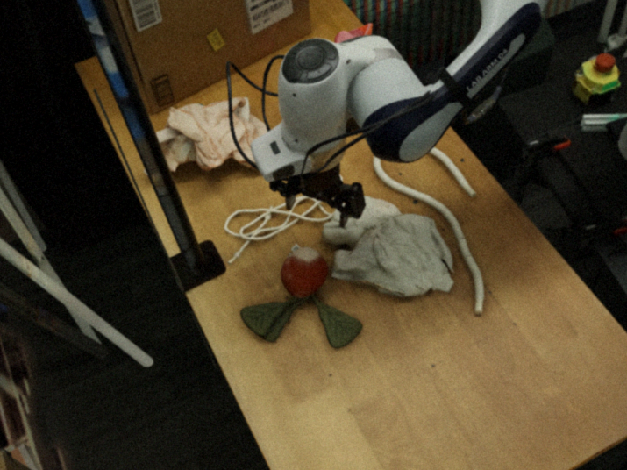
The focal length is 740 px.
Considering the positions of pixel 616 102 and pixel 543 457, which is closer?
pixel 543 457

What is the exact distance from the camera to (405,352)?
1.188 metres

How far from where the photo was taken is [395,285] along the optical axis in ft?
4.043

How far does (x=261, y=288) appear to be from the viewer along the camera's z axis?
50.08 inches

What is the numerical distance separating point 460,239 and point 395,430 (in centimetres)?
35.4

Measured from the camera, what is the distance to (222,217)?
1.362 metres

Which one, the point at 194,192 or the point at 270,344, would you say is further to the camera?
the point at 194,192

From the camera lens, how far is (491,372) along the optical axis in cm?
115.9

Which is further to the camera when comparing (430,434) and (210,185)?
(210,185)

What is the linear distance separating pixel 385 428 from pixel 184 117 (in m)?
0.652

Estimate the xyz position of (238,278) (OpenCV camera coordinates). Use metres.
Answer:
(-0.131, 0.075, 1.287)

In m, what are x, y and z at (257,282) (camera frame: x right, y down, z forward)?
(-0.097, 0.082, 1.279)

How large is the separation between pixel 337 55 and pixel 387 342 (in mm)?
500

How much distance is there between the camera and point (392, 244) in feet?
4.068

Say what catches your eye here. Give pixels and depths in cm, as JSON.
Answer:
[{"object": "radish plush toy", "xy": [265, 324], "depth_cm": 120.7}, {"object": "towel", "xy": [394, 265], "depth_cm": 122.4}, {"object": "thin white rope", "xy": [290, 213], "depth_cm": 133.6}, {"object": "stop button", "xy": [594, 73], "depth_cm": 154.9}, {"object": "thick white rope", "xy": [478, 283], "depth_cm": 123.1}]

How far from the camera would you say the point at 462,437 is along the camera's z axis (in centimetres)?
110.5

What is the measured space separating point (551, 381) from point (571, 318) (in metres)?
0.118

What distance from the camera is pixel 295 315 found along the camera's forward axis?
1.239 meters
